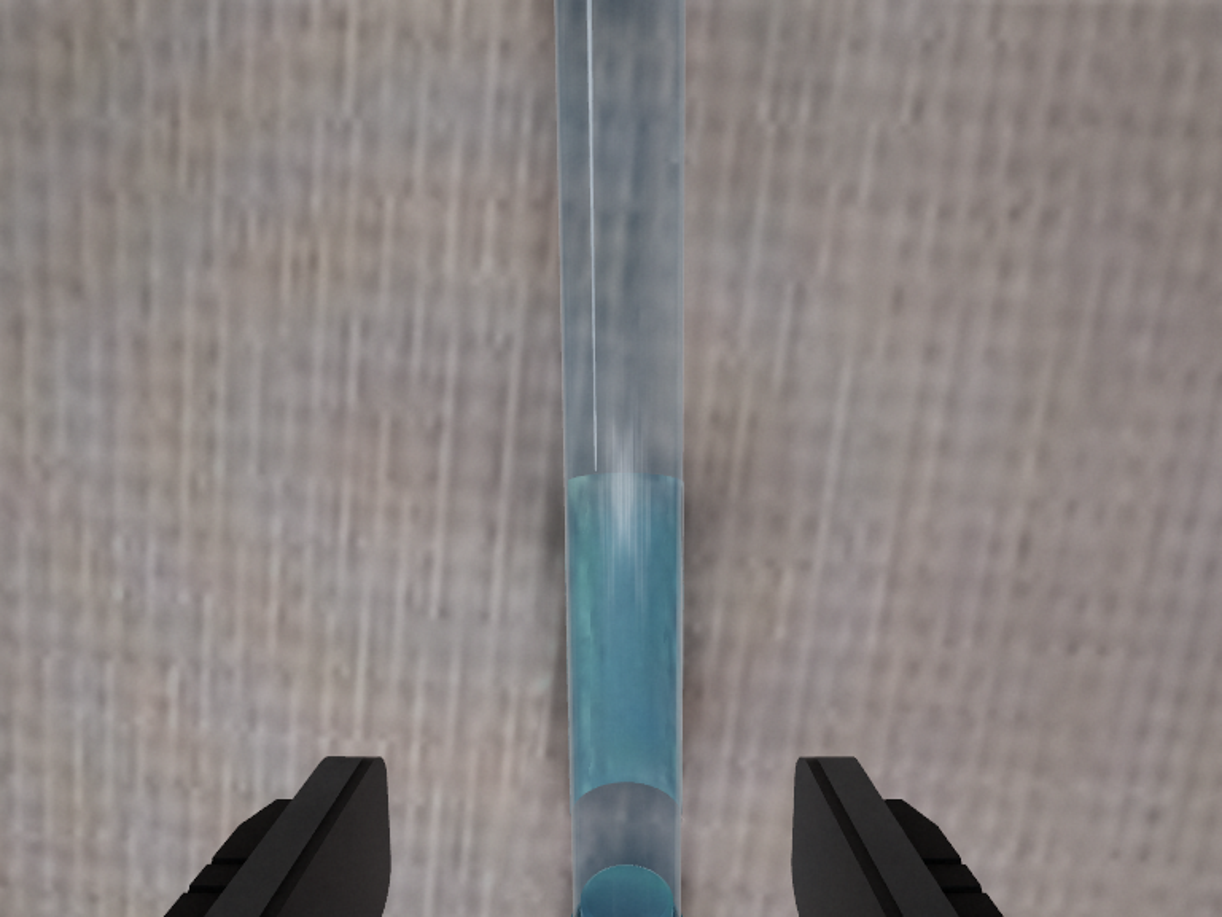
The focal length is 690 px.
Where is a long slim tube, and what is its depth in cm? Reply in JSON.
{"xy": [634, 136], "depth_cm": 13.6}
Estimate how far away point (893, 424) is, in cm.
17.5
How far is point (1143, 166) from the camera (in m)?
0.17
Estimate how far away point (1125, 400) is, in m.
0.17
